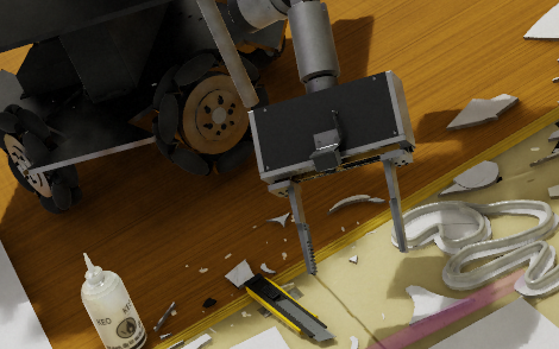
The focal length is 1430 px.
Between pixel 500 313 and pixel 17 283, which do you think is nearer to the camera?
pixel 500 313

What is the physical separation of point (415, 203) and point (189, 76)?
0.354 m

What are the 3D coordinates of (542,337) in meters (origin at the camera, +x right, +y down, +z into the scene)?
(0.266, 0.166, 1.478)

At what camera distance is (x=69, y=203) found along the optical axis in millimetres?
2007

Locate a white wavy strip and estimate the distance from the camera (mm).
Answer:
(445, 222), 1702 mm

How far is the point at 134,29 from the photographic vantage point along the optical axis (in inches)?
80.37

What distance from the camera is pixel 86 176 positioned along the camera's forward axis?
214.3cm

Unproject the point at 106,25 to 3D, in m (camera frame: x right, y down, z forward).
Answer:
(-0.237, -0.204, 1.945)

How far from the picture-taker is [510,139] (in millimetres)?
1801

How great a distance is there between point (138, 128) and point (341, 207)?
293mm

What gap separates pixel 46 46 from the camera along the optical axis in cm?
213.3

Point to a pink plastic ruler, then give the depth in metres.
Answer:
[428, 324], 1.556 metres

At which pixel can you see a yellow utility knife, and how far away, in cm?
(262, 294), 169.8 cm

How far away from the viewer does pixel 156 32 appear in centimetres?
211.9

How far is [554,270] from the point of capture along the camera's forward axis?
154.2 cm

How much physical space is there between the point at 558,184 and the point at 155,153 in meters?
0.665

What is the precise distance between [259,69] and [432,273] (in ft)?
2.122

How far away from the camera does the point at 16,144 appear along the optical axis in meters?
2.006

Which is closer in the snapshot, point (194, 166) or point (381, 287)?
point (381, 287)
